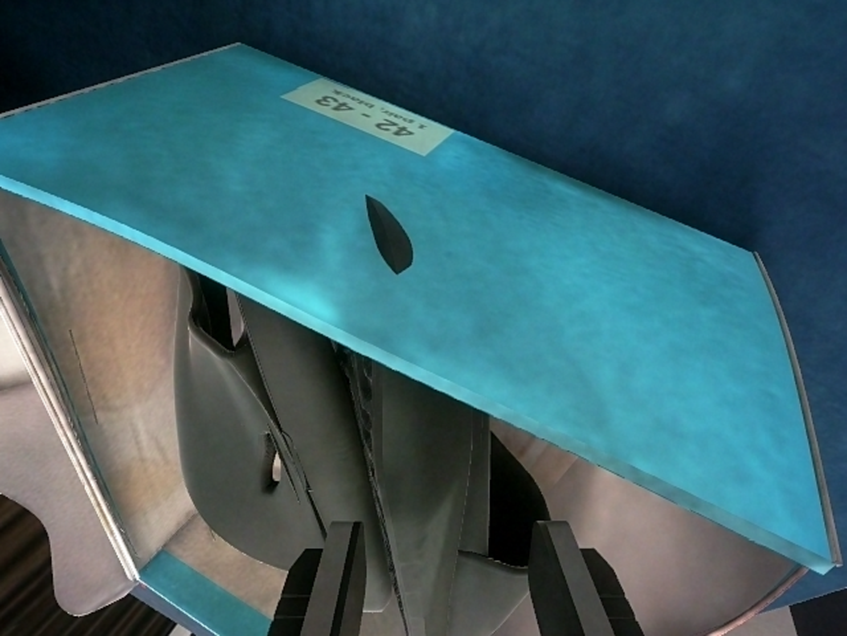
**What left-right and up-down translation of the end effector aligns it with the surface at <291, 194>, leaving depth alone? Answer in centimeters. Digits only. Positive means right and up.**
(-3.8, 7.7)

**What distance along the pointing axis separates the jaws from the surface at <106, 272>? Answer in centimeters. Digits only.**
7.7

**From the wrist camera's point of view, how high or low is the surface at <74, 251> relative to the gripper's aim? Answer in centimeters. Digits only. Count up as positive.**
5.7

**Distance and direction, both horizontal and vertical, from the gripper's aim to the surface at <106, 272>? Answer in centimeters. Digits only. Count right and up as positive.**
(-11.7, 4.7)

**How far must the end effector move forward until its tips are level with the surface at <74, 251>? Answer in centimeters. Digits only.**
6.6

